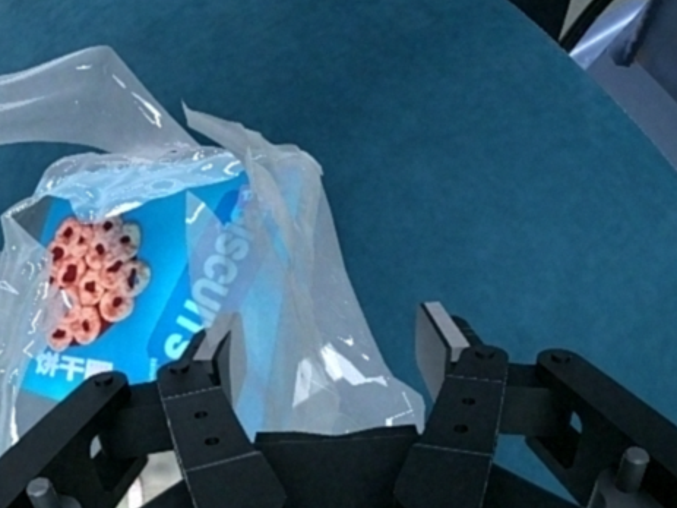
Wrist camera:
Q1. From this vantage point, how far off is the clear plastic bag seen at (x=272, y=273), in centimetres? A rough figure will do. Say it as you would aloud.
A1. fifteen centimetres

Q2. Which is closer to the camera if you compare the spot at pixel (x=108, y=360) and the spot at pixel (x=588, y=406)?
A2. the spot at pixel (x=588, y=406)

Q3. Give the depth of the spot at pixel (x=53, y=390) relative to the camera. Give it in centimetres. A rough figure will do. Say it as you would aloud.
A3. twenty-one centimetres

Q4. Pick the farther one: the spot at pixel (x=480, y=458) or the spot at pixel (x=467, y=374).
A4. the spot at pixel (x=467, y=374)

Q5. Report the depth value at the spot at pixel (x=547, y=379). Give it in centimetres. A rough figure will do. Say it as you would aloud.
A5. ten centimetres

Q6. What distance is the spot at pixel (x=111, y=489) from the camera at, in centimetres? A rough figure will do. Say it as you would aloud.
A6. nine centimetres

